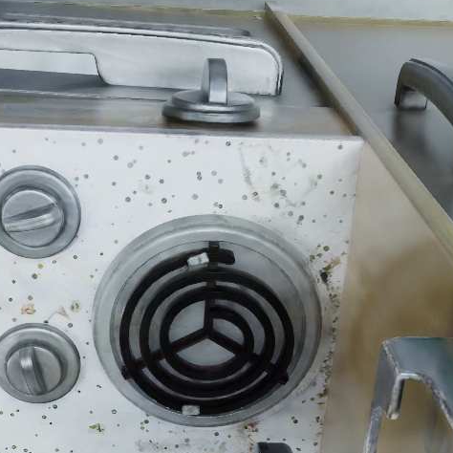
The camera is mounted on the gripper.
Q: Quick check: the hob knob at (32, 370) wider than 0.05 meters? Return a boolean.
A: False
